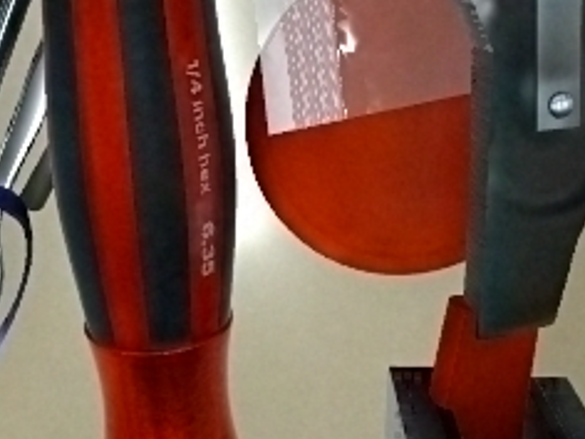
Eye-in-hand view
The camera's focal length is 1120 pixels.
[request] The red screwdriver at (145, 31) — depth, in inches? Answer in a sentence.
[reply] That's 6.6 inches.
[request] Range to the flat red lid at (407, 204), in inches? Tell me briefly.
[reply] Looks like 8.2 inches.
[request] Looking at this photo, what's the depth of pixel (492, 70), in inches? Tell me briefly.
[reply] About 5.5 inches.
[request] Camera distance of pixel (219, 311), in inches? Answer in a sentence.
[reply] That's 7.6 inches.
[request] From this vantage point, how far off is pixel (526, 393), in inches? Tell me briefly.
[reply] Somewhere near 6.1 inches.
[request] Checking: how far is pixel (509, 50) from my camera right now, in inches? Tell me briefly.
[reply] Maybe 5.4 inches.
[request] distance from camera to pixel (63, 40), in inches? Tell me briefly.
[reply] Roughly 6.7 inches from the viewpoint.
